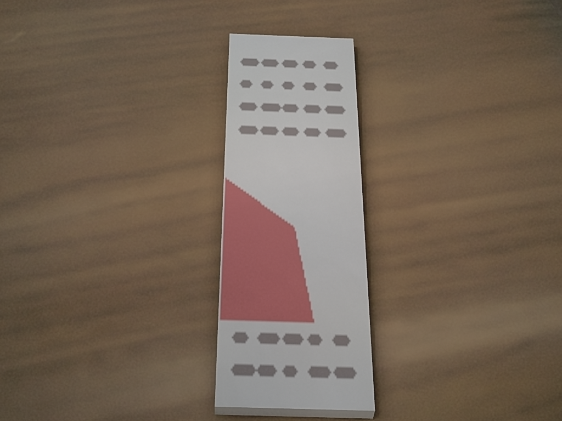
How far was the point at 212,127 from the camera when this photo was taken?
0.313 metres

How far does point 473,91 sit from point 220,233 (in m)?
0.092

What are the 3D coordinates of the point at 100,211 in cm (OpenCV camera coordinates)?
(-4.8, 0.0, 29.3)

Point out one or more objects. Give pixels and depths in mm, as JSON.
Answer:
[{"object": "flat white rectangular strip", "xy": [282, 161], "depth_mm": 301}]

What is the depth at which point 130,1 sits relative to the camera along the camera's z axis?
34.3 cm

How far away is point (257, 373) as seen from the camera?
26.1cm

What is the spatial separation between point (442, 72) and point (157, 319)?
12.0 cm

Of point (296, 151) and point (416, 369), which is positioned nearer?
point (416, 369)

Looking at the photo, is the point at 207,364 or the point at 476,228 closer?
the point at 207,364

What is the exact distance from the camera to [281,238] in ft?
0.936

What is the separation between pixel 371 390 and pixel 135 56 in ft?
0.422

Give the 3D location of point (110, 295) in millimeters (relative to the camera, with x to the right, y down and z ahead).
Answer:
(-43, 21, 277)

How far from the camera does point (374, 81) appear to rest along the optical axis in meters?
0.328

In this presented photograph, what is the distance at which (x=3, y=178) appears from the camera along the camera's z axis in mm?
298

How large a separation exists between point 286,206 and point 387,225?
0.027m

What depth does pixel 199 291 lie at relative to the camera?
279 mm

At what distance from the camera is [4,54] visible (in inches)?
12.84

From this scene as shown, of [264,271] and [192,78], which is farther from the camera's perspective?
[192,78]
